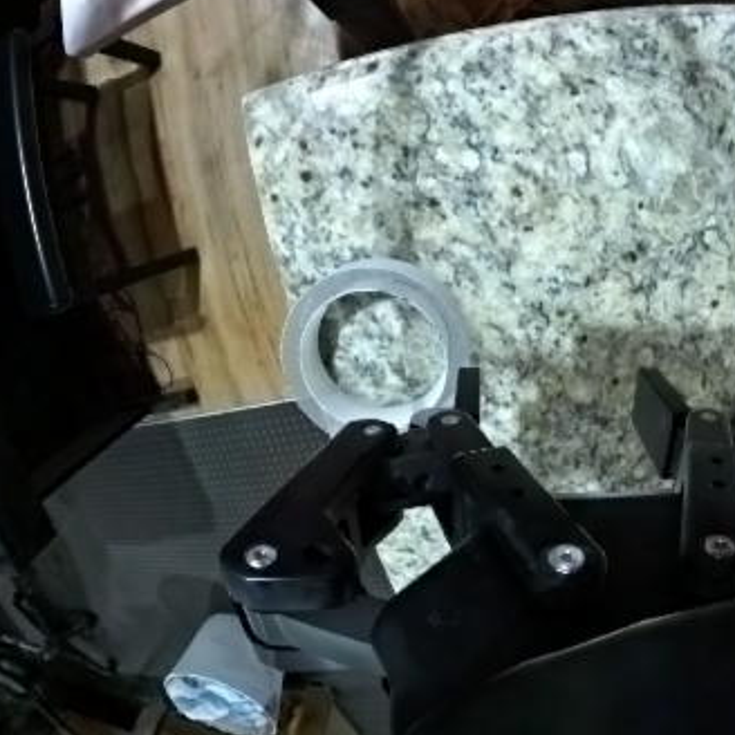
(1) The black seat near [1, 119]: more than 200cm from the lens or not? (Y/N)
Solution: N
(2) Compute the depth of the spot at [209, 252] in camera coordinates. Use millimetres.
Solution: 1211mm
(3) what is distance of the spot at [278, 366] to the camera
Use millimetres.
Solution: 1278mm
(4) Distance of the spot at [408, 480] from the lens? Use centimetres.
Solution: 11.8cm
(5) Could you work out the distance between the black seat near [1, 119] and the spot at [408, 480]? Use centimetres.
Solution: 109.2cm
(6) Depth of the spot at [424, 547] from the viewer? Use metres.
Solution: 0.328m
